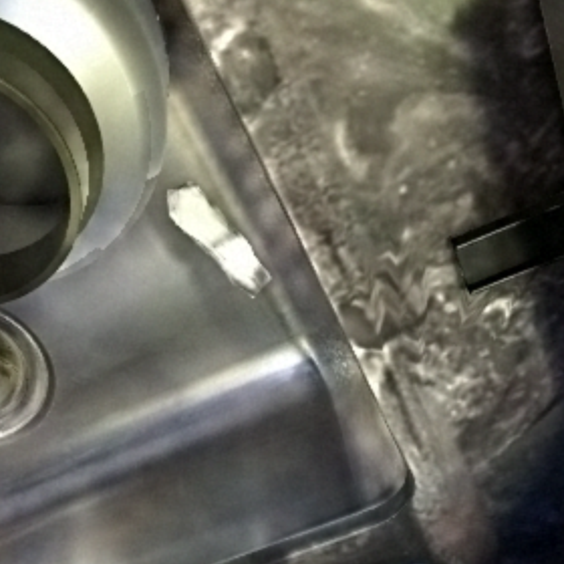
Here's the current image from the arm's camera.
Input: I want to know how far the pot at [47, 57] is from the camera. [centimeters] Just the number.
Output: 32.6
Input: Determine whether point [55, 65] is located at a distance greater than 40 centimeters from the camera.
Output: No.
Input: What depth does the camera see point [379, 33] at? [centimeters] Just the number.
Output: 32.1
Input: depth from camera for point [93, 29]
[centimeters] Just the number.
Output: 34.3
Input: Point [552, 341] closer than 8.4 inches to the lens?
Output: No.
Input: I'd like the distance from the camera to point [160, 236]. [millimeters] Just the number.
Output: 516
